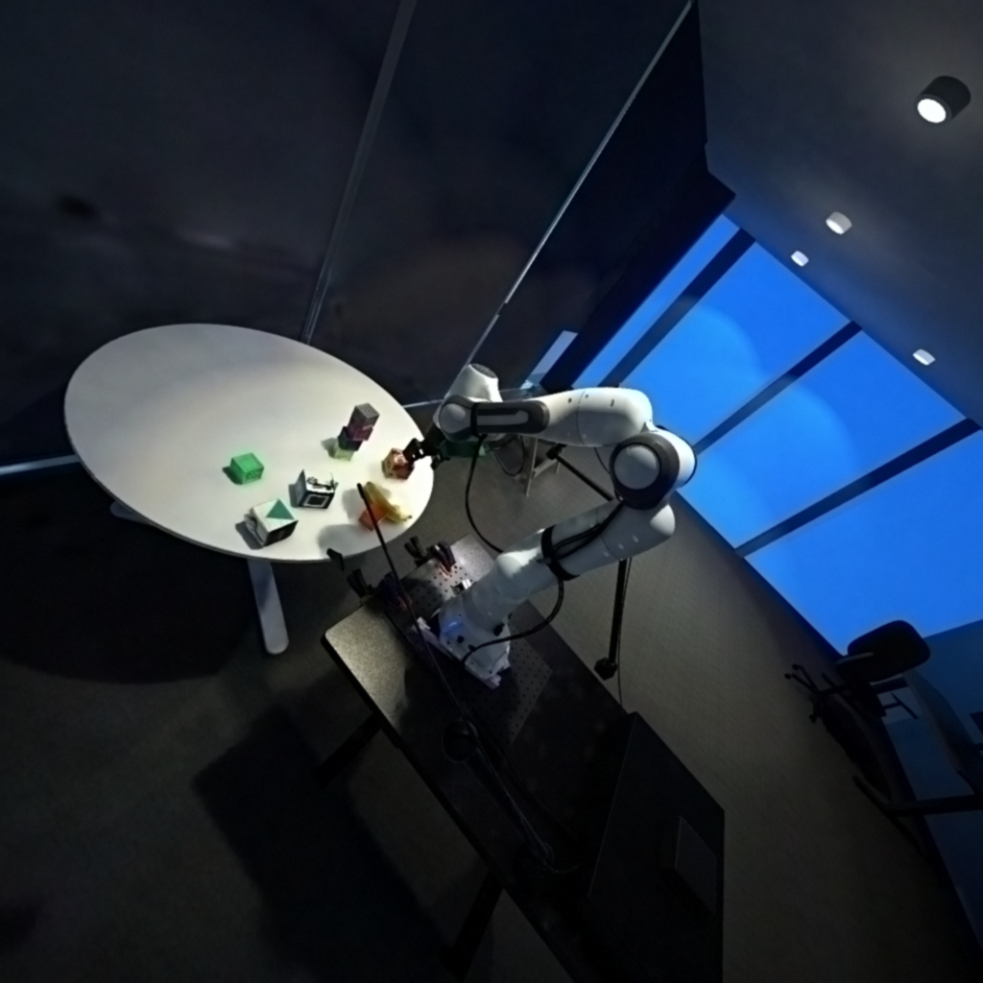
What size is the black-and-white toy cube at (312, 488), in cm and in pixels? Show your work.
Physical span ~ 11.3 cm
Opposite edges: (294, 487), (334, 490)
Span in the image = sqrt((334 - 294)**2 + (490 - 487)**2) = 40 px
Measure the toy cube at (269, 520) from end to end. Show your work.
Physical span ~ 10.9 cm
Opposite edges: (258, 504), (284, 539)
Span in the image = sqrt((284 - 258)**2 + (539 - 504)**2) = 44 px
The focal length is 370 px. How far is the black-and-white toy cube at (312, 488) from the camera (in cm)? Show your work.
Depth = focal length * physical span / span in the image = 370 * 11.3 / 40 = 104.5 cm
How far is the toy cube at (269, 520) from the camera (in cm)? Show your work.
Depth = focal length * physical span / span in the image = 370 * 10.9 / 44 = 91.7 cm
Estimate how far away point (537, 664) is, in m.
1.11
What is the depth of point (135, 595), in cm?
130.5
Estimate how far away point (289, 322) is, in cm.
164.6
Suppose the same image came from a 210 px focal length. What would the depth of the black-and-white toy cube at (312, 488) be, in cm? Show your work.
Depth = focal length * physical span / span in the image = 210 * 11.3 / 40 = 59.3 cm
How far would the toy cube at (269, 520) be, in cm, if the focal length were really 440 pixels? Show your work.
Depth = focal length * physical span / span in the image = 440 * 10.9 / 44 = 109.0 cm
